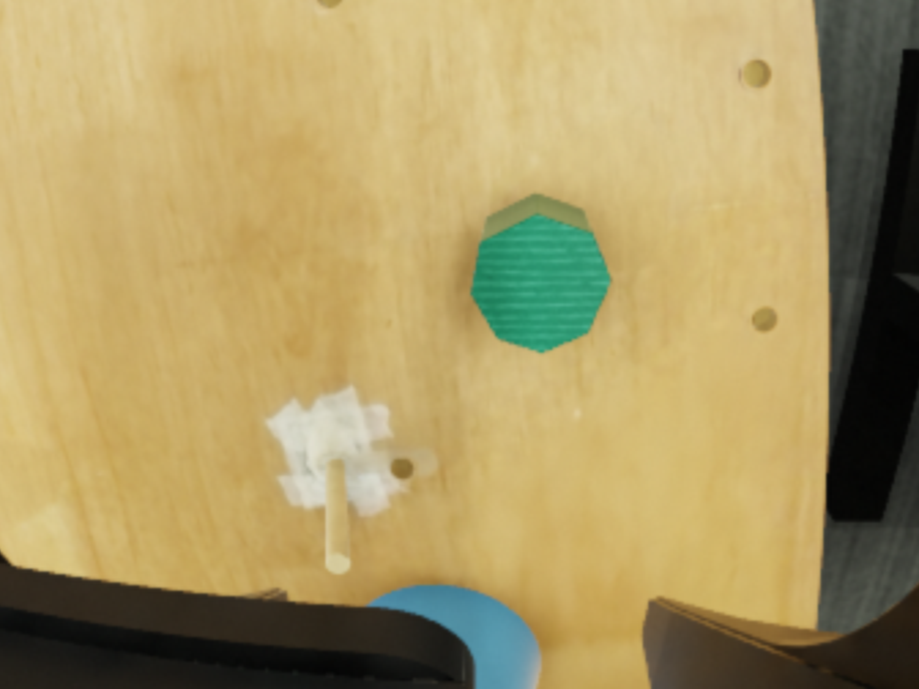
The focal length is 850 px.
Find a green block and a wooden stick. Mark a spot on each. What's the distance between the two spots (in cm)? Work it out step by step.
Green block: at (534, 244), depth ≈ 22.9 cm
Wooden stick: at (326, 455), depth ≈ 27.9 cm
Gap across the image ≈ 9.9 cm
Depth gap = 27.9 - 22.9 = 5.0 cm
Straight-line distance = √(gap across the image² + depth gap²) = √(9.9² + 5.0²) = 11.1 cm
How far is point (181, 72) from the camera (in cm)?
25.7
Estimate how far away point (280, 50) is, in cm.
25.4
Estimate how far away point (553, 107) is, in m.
0.256
